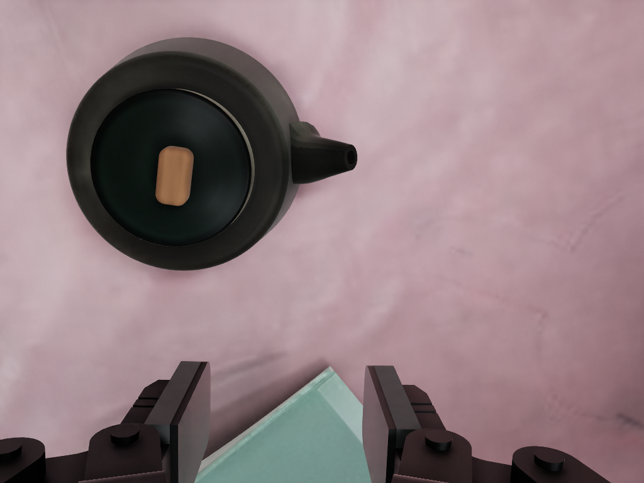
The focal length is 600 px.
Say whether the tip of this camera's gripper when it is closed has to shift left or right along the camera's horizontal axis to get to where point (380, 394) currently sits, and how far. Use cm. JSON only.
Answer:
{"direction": "right", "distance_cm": 2.2}

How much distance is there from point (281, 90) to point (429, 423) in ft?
0.561

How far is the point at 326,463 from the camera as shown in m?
0.331

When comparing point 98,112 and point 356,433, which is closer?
point 98,112

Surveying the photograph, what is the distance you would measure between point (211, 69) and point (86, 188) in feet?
0.219

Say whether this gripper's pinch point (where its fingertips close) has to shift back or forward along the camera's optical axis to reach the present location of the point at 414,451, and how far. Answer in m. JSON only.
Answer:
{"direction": "back", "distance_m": 0.042}

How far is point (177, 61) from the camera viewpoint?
0.220 metres

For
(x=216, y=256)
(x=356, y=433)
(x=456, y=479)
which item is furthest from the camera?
(x=356, y=433)

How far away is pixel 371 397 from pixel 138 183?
0.130 meters

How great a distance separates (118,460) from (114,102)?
0.156 meters

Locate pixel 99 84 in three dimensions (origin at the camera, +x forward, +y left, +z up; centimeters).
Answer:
(22.1, 8.2, 5.8)

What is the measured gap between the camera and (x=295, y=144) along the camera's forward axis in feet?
0.787

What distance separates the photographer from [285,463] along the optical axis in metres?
0.330

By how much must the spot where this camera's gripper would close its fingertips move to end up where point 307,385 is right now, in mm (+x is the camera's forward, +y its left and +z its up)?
(160, -1, -33)

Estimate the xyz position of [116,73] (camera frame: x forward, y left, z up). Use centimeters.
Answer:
(22.0, 7.5, 6.2)

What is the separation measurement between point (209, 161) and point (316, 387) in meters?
0.147

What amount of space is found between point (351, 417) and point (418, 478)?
0.242m

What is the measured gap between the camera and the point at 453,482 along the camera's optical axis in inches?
3.83

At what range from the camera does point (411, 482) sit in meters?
0.088

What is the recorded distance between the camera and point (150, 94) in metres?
0.218

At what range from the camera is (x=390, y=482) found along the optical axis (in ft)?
0.389

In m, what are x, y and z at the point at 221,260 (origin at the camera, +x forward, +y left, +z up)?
(0.242, 0.041, -0.007)

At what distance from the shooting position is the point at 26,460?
99 mm

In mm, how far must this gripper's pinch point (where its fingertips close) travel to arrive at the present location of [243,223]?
103

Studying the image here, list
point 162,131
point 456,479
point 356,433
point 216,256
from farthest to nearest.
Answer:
point 356,433
point 216,256
point 162,131
point 456,479

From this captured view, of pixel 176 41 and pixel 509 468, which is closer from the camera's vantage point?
pixel 509 468

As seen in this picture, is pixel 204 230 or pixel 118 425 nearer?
pixel 118 425
